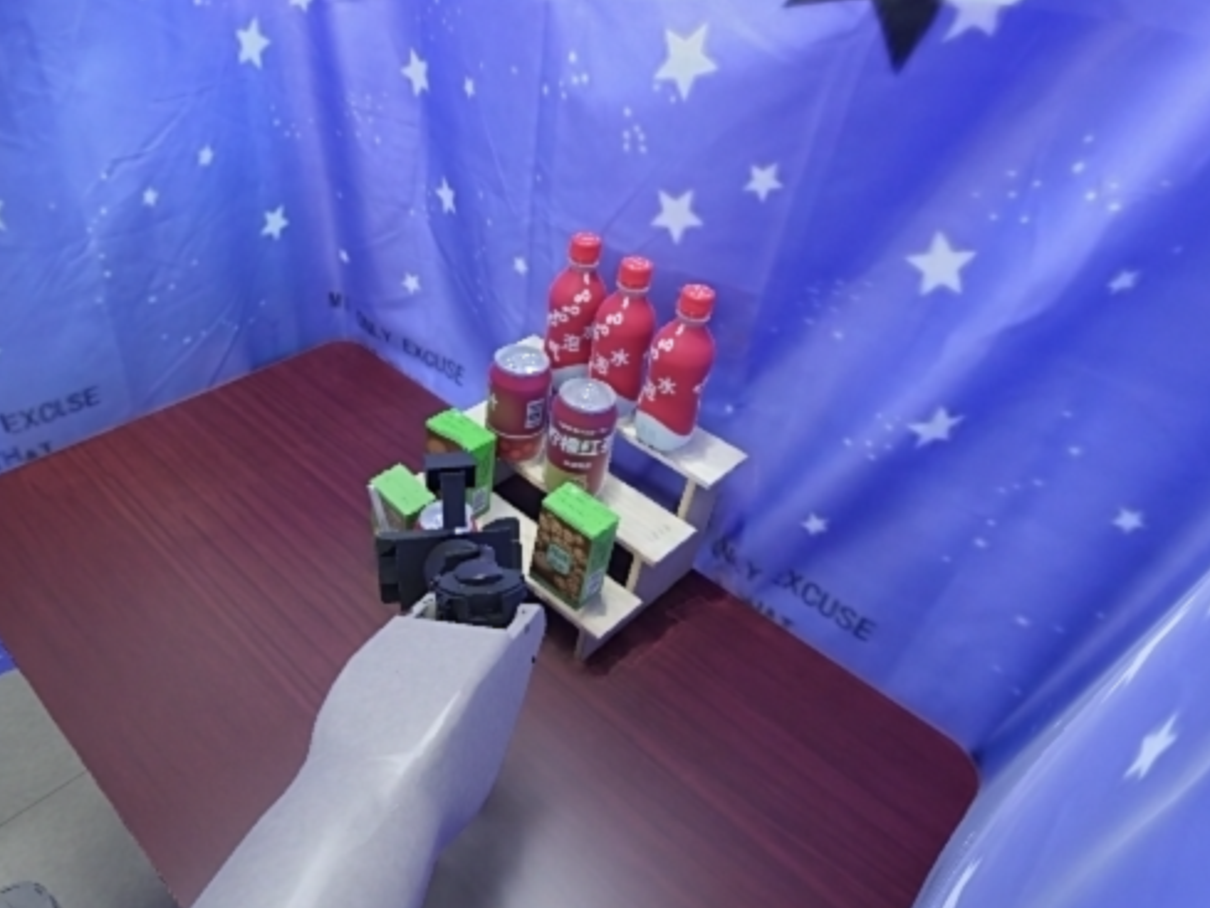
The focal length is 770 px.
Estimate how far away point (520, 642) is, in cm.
52.2
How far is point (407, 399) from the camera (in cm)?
109.8
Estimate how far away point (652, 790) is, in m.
0.69
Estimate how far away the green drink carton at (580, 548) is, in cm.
74.0
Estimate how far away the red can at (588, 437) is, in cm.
74.7
